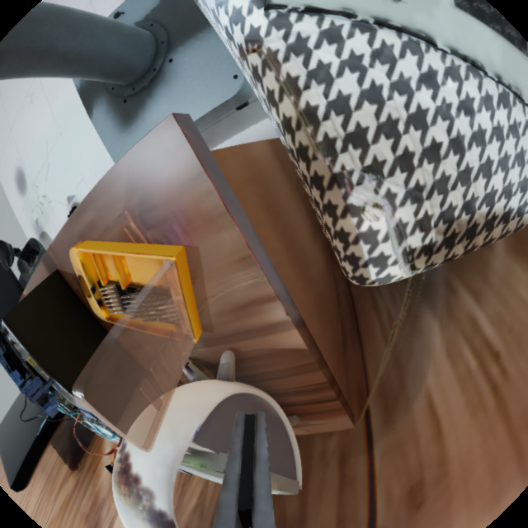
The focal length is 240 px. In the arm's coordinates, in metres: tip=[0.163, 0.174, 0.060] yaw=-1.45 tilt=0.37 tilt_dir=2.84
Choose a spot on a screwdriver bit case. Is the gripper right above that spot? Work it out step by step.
Screwdriver bit case: pixel (128, 364)
Where the gripper would land: (275, 305)
Offset right in the picture: about -0.067 m
Offset up in the picture: about 0.026 m, ignoring height (the point only appears below the landing spot because of the viewpoint)
Picture right, in the arm's axes = (cos(yaw), sin(yaw)) = (cos(-1.45), sin(-1.45)) = (0.121, -0.993)
Picture up, in the arm's axes = (-sin(yaw), cos(yaw)) = (0.993, 0.121)
Move = offset right * picture right + offset up * picture up = -0.067 * (0.121, -0.993) + 0.026 * (0.993, 0.121) = (0.018, 0.070) m
Goal = tip + move = (0.163, 0.174) + (0.018, 0.070) = (0.181, 0.244) m
Length of the move = sqrt(0.018^2 + 0.070^2) = 0.072 m
Lined up (within 0.02 m)? 0.072 >= 0.02, so no
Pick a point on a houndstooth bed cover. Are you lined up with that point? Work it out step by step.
Houndstooth bed cover: pixel (392, 165)
Where the gripper would land: (275, 305)
Offset right in the picture: about 0.112 m
Offset up in the picture: about 0.104 m
Picture right, in the arm's axes = (cos(yaw), sin(yaw)) = (cos(-1.45), sin(-1.45)) = (0.121, -0.993)
Picture up, in the arm's axes = (-sin(yaw), cos(yaw)) = (0.993, 0.121)
Move = offset right * picture right + offset up * picture up = 0.112 * (0.121, -0.993) + 0.104 * (0.993, 0.121) = (0.117, -0.099) m
Goal = tip + move = (0.163, 0.174) + (0.117, -0.099) = (0.280, 0.075) m
Length of the move = sqrt(0.117^2 + (-0.099)^2) = 0.153 m
Lined up (within 0.02 m)? 0.153 >= 0.02, so no
